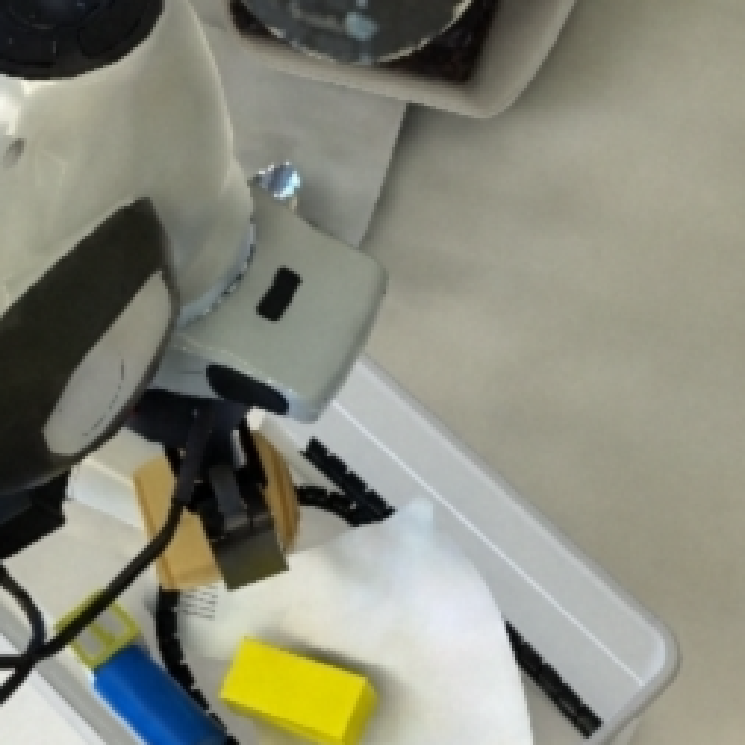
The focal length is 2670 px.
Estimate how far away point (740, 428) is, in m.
1.216
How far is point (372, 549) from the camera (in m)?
1.211
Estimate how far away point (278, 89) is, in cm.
133.7
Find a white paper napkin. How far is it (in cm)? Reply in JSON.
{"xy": [419, 625], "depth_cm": 119.2}
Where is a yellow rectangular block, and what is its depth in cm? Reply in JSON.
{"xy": [284, 678], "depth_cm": 118.2}
